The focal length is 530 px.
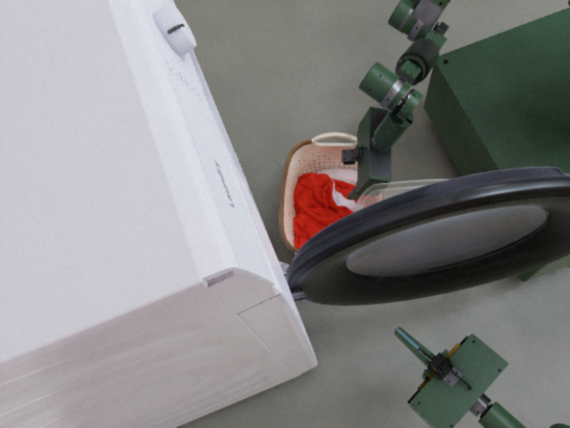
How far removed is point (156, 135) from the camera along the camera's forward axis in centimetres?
46.9

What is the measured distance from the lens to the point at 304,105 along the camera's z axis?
1.466 metres

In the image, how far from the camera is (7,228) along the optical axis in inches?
17.68

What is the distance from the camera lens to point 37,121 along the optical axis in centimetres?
48.8

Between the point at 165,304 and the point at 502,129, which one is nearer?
the point at 165,304

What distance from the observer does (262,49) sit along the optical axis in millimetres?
1553

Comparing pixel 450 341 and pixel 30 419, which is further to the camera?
pixel 450 341

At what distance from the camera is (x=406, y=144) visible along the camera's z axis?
54.63 inches

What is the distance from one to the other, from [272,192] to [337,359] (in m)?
0.453

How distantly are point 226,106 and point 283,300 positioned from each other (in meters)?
1.022

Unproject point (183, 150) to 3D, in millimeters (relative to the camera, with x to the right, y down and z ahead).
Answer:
(-89, -56, 461)

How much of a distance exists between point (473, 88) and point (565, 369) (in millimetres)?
644

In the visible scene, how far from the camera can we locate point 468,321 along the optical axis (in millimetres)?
1204

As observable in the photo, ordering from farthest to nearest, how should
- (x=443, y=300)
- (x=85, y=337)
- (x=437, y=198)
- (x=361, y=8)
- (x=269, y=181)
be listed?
(x=361, y=8) → (x=269, y=181) → (x=443, y=300) → (x=437, y=198) → (x=85, y=337)

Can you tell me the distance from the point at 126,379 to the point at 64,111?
1.007 feet

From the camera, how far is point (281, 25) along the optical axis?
1578 mm

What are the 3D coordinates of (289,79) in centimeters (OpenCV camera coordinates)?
(1.1, -38.3, 150.3)

